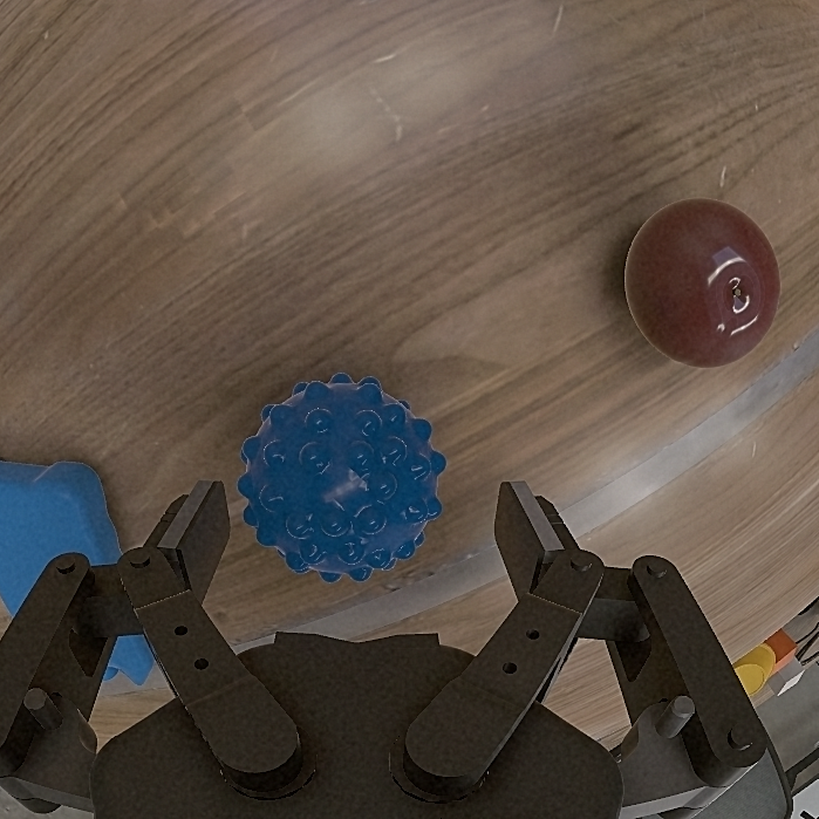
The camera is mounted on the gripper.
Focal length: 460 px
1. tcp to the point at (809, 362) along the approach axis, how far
Looks like 0.028 metres.
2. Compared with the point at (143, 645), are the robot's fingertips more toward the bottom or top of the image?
The robot's fingertips are closer to the top edge than the point at (143, 645).
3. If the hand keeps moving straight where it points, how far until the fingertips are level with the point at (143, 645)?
0.008 metres ahead.
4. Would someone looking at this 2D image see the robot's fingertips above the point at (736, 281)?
No.
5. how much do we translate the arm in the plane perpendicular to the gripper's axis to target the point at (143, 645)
Go 0.108 metres to the left and 0.100 metres down.
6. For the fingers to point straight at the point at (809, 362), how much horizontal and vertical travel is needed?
Move the gripper 0.226 metres to the right and 0.038 metres up.
